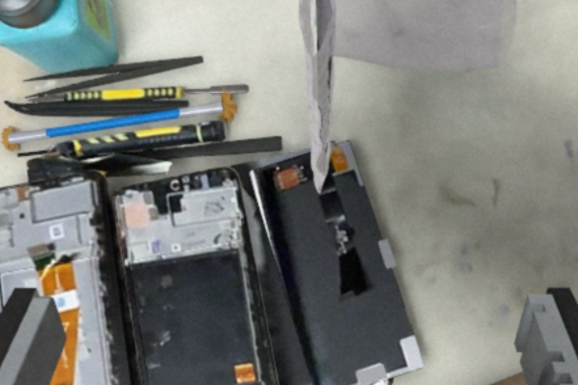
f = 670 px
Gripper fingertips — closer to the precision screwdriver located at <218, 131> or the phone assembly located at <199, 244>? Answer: phone assembly
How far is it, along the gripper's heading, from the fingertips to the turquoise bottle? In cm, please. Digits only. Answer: 27.8
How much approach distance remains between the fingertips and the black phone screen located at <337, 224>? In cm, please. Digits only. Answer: 23.4
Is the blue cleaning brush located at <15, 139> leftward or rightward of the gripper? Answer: left
